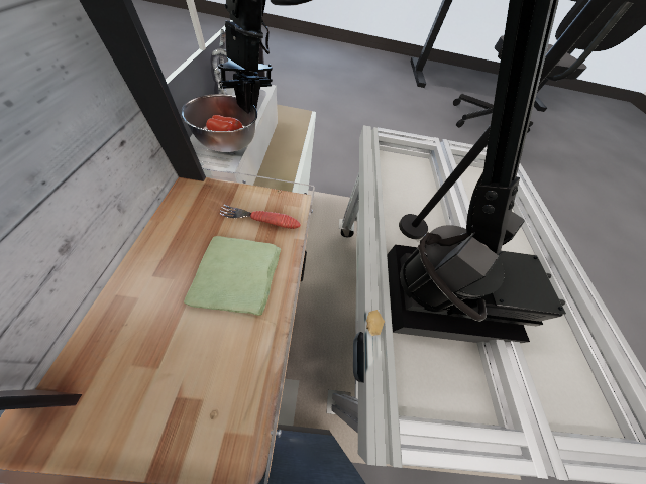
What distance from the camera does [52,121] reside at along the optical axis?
0.203 metres

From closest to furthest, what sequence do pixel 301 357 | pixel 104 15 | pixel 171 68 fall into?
pixel 104 15
pixel 301 357
pixel 171 68

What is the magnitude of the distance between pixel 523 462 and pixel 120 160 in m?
0.608

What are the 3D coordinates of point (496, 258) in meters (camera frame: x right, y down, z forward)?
(0.167, 0.016, 0.210)

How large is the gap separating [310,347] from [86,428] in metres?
0.589

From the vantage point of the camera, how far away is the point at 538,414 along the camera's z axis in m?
0.279

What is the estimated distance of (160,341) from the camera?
0.851ft

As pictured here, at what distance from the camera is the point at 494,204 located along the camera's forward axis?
0.645 ft

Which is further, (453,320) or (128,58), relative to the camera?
(453,320)

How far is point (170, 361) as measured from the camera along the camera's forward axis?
250mm

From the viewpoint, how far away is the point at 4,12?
0.164 metres

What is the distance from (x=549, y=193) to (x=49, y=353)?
2.124 metres

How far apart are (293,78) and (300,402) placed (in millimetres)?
2113

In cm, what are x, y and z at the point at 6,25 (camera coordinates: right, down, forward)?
(-24.2, -16.6, 16.6)

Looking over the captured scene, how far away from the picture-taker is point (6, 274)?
0.188 meters

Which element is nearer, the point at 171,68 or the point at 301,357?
the point at 301,357

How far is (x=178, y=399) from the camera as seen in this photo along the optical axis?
23.4 centimetres
